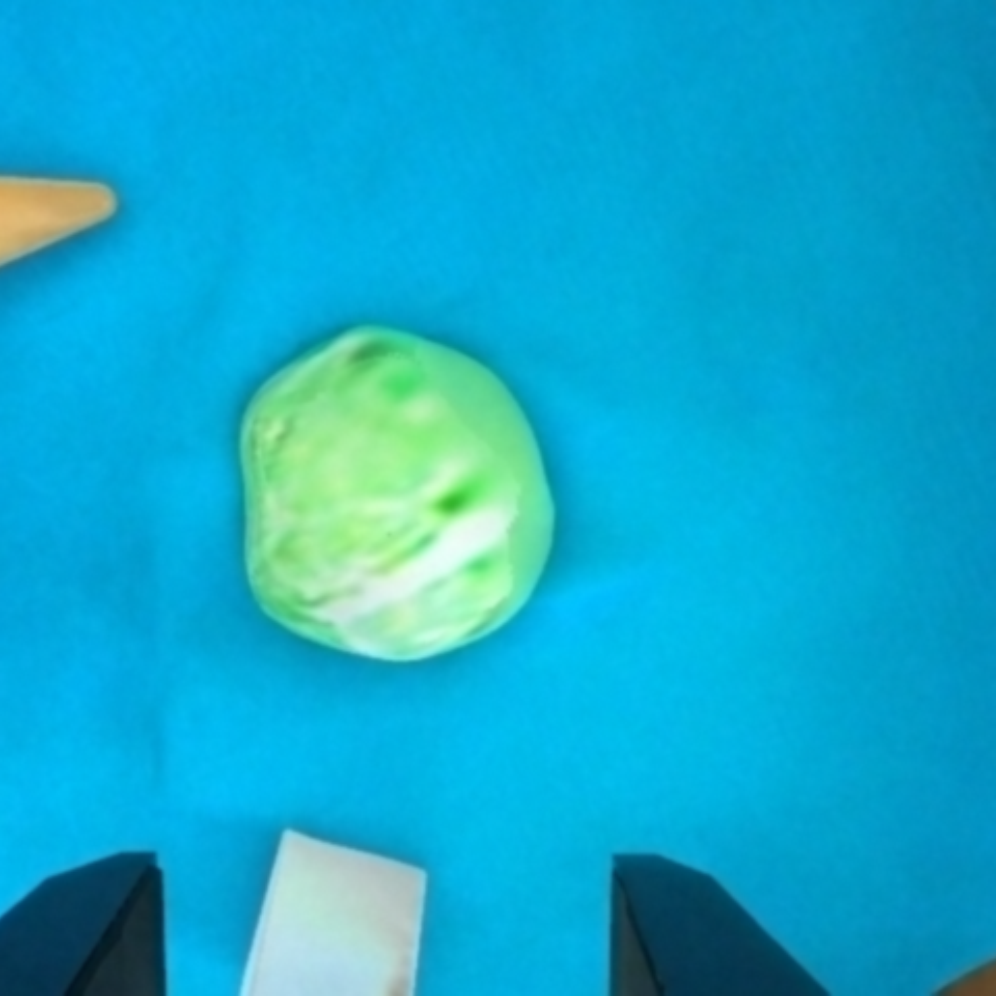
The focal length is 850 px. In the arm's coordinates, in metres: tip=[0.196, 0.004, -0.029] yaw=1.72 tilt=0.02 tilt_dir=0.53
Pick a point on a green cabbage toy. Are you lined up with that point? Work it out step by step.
Green cabbage toy: at (391, 523)
Going straight down, the gripper lands at: (400, 725)
Error right in the image: about -0.001 m
Error up in the image: about 0.044 m
Image right, in the arm's axes = (cos(yaw), sin(yaw)) = (cos(1.72), sin(1.72)) = (-0.149, 0.989)
Image up, in the arm's axes = (-sin(yaw), cos(yaw)) = (-0.989, -0.149)
Move = error right * image right + error up * image up = -0.001 * (-0.149, 0.989) + 0.044 * (-0.989, -0.149) = (-0.043, -0.008) m
New position = tip + move = (0.196, 0.004) + (-0.043, -0.008) = (0.153, -0.004) m
Length of the move = sqrt((-0.043)^2 + (-0.008)^2) = 0.044 m
Lined up (within 0.02 m)? 0.044 >= 0.02, so no
